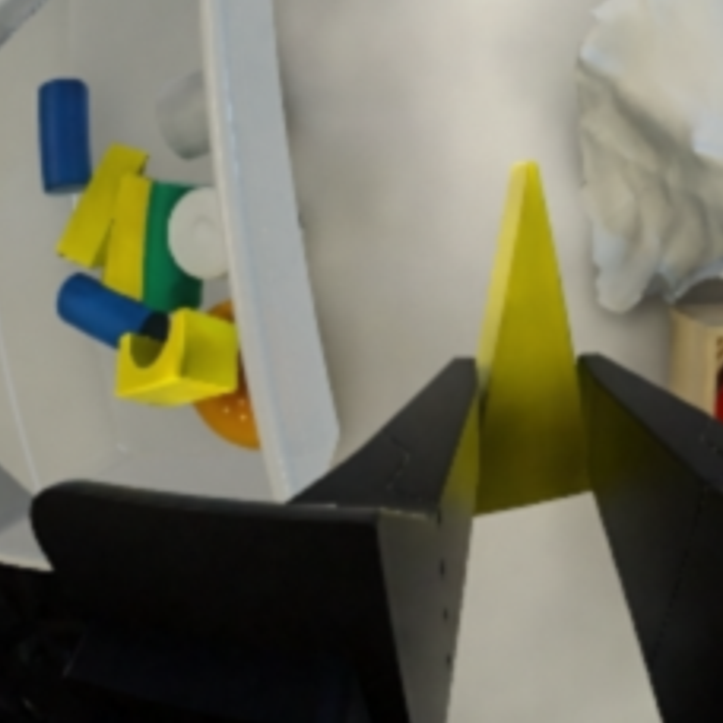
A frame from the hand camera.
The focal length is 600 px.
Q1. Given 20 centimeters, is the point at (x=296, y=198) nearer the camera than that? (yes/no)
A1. No

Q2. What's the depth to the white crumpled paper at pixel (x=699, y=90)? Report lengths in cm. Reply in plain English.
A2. Roughly 16.5 centimeters.

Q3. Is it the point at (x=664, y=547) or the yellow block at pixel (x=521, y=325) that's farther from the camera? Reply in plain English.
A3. I'd go with the yellow block at pixel (x=521, y=325).

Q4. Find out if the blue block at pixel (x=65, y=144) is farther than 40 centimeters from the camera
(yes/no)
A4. No

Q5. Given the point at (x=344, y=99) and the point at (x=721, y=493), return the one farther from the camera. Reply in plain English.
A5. The point at (x=344, y=99), by depth.

